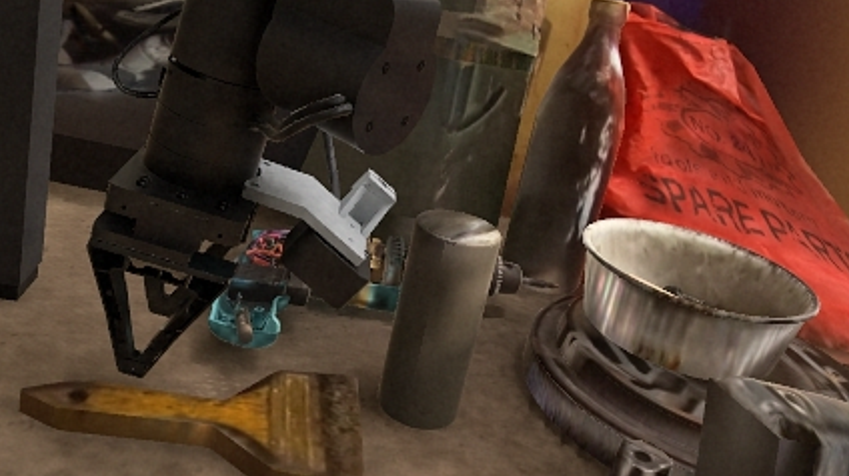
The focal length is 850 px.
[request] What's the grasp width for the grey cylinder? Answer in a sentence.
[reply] To fit around the grey cylinder, the fingers should spread 5.0 cm.
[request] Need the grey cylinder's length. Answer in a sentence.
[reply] The longest measurement of the grey cylinder is around 13.2 cm.
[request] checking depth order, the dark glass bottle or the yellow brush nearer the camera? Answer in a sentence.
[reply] Comparing how far the dark glass bottle and the yellow brush are from the camera, the nearer is the yellow brush.
